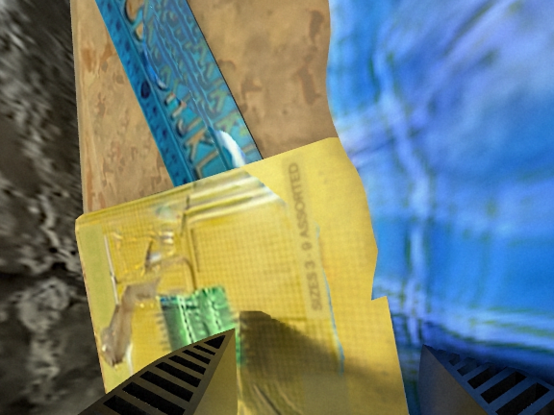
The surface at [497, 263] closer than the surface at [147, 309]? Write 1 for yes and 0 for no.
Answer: 1
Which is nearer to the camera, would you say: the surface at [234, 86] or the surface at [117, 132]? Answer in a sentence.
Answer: The nearer one is the surface at [234, 86].
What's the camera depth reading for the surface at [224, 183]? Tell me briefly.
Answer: About 7.8 centimeters.
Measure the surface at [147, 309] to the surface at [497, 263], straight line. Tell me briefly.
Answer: approx 10.9 centimeters
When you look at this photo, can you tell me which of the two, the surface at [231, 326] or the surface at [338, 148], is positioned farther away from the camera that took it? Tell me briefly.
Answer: The surface at [231, 326].
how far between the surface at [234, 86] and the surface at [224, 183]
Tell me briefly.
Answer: Around 3.5 centimeters, point to point.
